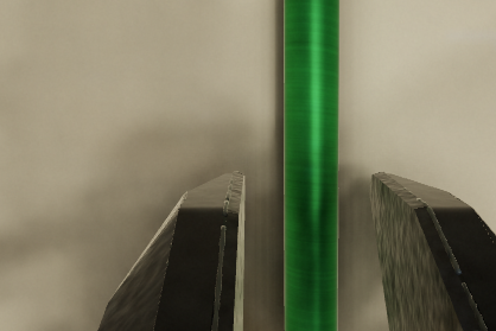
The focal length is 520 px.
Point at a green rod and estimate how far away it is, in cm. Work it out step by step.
Pixel: (309, 52)
Edge pixels: (283, 174), (338, 174)
Size in pixels = 338 - 283 = 55 px
True size: about 1.2 cm
Distance from the camera = focal length * true size / size in pixels = 520 * 1.2 / 55 = 11.3 cm
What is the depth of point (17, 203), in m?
0.12
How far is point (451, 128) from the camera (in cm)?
12.1
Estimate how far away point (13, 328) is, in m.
0.12
